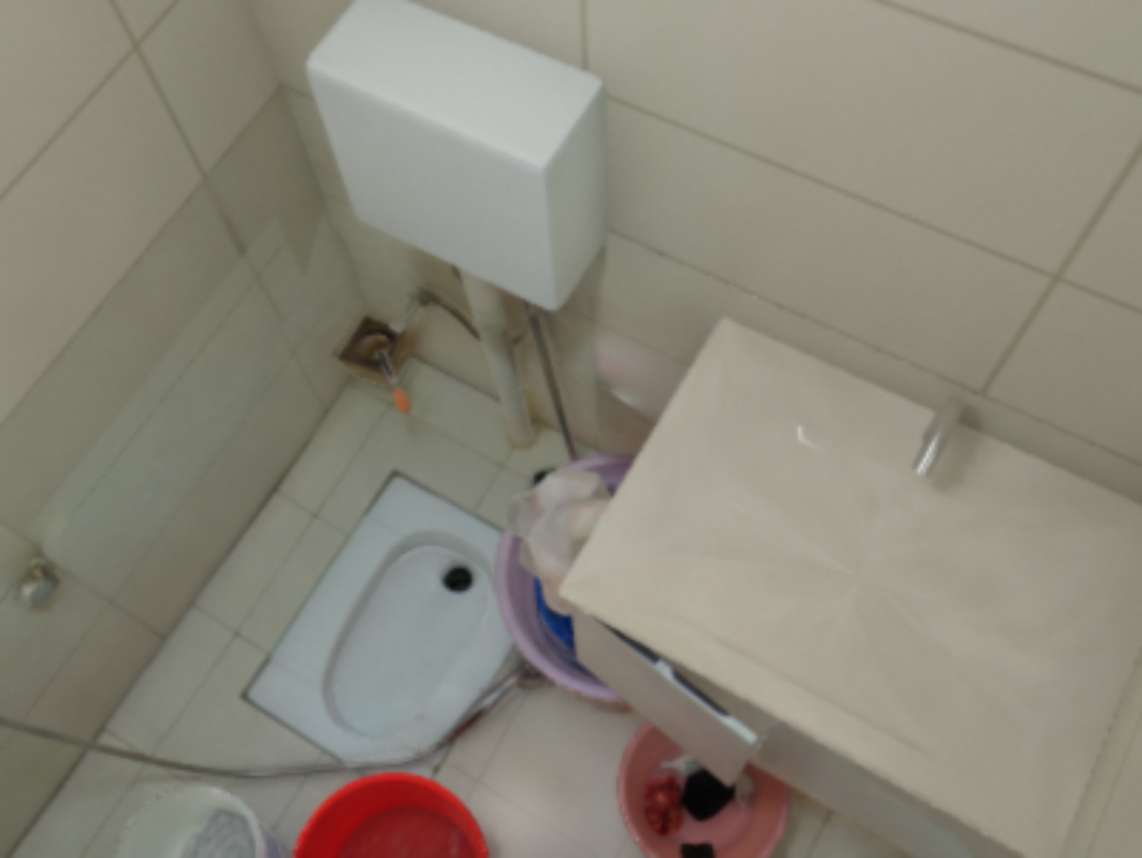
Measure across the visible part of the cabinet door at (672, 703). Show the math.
Real span ≈ 33.5 cm
Opposite edges: (571, 618), (744, 763)
Span in pixels = √((744 − 571)² + (763 − 618)²) = 226 px
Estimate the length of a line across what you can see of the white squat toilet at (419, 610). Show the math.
Real span ≈ 58.1 cm
Opposite edges: (328, 752), (480, 517)
Span in pixels = √((480 − 328)² + (752 − 517)²) = 280 px
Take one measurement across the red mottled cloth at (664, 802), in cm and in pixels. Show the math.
Real span ≈ 10.1 cm
Opposite edges: (664, 778), (664, 834)
Span in pixels = 834 − 778 = 56 px
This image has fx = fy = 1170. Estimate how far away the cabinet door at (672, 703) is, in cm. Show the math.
Depth = focal length × real span ÷ span in pixels = 1170 × 33.5 ÷ 226 = 173.4 cm
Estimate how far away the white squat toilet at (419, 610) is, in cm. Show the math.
Depth = focal length × real span ÷ span in pixels = 1170 × 58.1 ÷ 280 = 242.8 cm
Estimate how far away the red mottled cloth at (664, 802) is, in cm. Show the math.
Depth = focal length × real span ÷ span in pixels = 1170 × 10.1 ÷ 56 = 211.0 cm
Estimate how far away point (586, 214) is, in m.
1.635
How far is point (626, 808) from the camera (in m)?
2.142
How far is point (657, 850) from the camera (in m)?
2.122
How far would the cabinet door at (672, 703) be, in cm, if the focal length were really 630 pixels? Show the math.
Depth = focal length × real span ÷ span in pixels = 630 × 33.5 ÷ 226 = 93.4 cm
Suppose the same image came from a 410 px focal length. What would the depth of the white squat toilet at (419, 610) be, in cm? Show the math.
Depth = focal length × real span ÷ span in pixels = 410 × 58.1 ÷ 280 = 85.1 cm
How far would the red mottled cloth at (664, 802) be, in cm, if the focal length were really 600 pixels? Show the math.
Depth = focal length × real span ÷ span in pixels = 600 × 10.1 ÷ 56 = 108.2 cm
